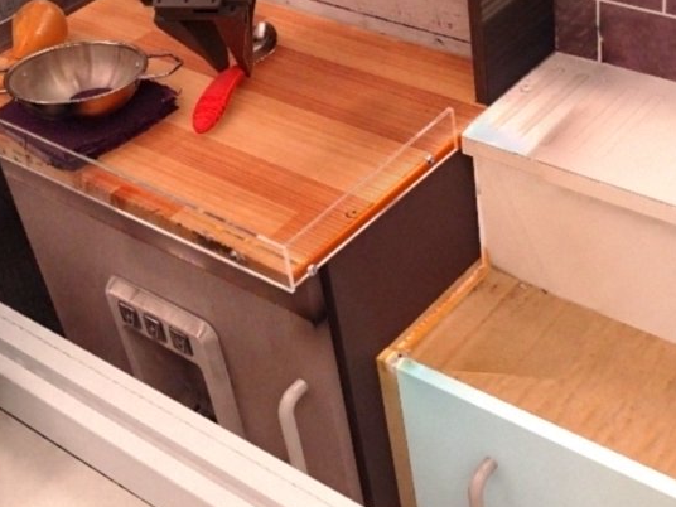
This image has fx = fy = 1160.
Prompt: quick q: the spoon at (217, 97) under 2000 millimetres from the cam?
Response: yes

Prompt: In three-dimensional space, how far apart are the silver metal kadai at (32, 83) and the spoon at (217, 97)? Spell it out.
Response: one hundred forty-one millimetres

Prompt: How far from the camera would you say the silver metal kadai at (32, 83) is? Spell it out.
Response: eight hundred forty-three millimetres

